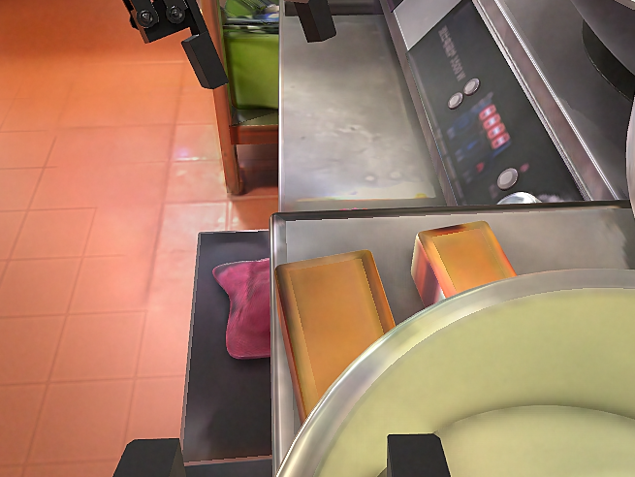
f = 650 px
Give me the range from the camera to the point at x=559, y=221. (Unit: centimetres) about 24.7 cm
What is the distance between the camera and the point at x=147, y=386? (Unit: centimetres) about 112.0 cm
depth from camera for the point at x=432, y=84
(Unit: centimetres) about 58.2 cm
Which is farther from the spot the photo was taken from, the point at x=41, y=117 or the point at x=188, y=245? the point at x=41, y=117
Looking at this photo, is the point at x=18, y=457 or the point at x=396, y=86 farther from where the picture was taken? the point at x=18, y=457
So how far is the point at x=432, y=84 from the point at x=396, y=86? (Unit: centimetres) about 19.8 cm
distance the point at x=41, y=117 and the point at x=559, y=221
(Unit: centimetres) about 167.4 cm
